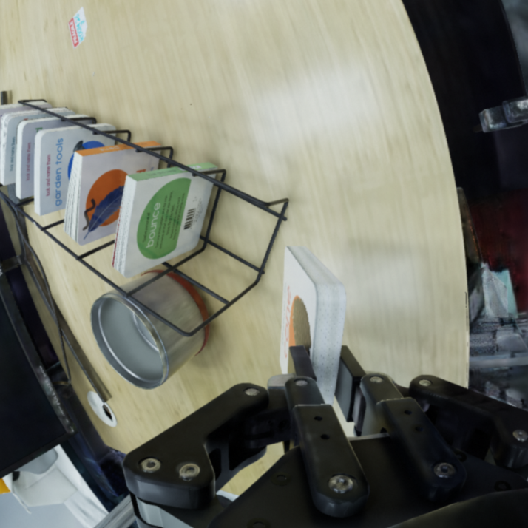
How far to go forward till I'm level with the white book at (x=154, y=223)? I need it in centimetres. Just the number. 12.4
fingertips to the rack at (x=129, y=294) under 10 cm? No
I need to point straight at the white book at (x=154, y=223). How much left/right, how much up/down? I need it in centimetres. left 11.2, up 6.3
